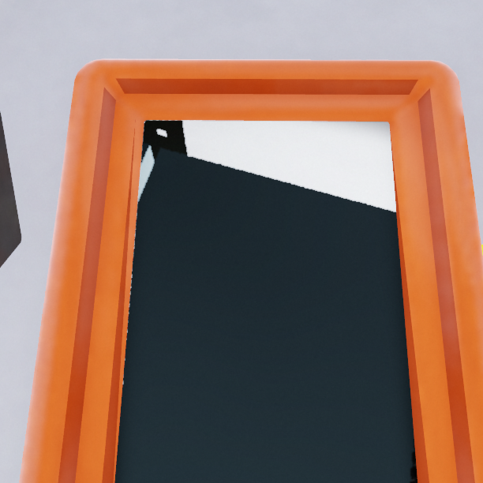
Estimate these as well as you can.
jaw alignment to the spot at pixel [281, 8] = 0.4 cm right, then 1.7 cm up
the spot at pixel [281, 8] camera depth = 15.3 cm
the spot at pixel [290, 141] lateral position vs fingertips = 0.5 cm right
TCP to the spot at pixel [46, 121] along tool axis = 3.4 cm
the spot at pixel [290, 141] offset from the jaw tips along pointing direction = 1.8 cm
